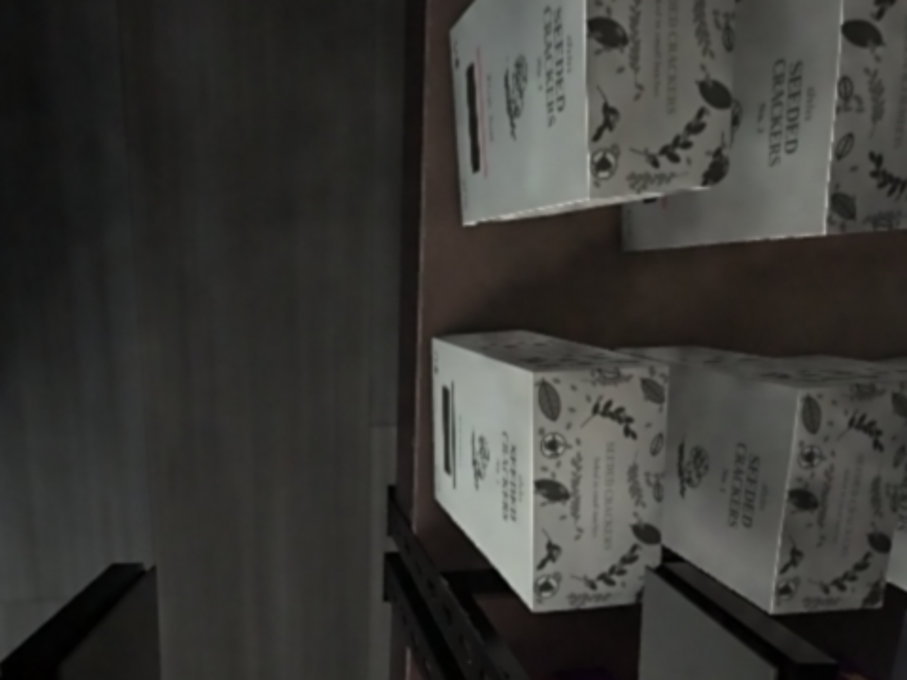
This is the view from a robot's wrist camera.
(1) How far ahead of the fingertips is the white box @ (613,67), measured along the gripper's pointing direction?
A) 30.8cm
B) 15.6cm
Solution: B
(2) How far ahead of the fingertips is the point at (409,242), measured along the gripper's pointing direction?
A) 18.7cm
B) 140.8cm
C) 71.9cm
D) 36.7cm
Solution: D
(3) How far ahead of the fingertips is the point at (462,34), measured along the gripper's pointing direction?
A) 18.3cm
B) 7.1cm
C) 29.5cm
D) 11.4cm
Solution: C
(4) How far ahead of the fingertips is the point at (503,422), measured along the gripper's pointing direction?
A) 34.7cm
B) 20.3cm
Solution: B
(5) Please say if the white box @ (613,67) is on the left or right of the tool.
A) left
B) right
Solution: B
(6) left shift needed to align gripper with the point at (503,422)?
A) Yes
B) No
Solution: B
